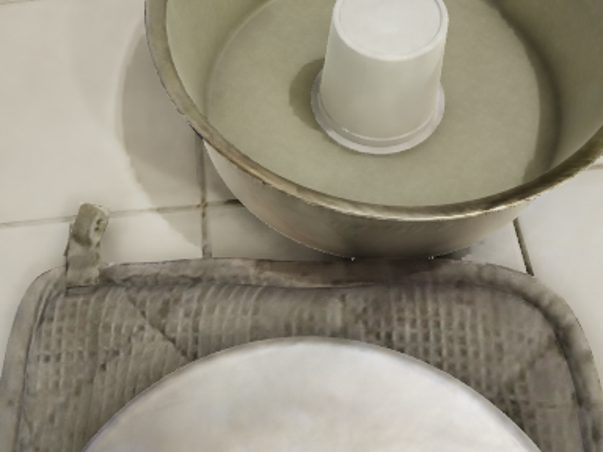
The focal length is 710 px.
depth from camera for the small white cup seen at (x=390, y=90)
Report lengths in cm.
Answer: 24.0
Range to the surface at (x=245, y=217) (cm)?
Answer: 26.0
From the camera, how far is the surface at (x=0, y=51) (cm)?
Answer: 29.6
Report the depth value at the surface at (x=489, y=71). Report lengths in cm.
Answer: 28.5
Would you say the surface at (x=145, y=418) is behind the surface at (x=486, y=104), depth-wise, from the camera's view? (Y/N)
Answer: N
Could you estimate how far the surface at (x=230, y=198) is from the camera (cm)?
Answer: 26.3
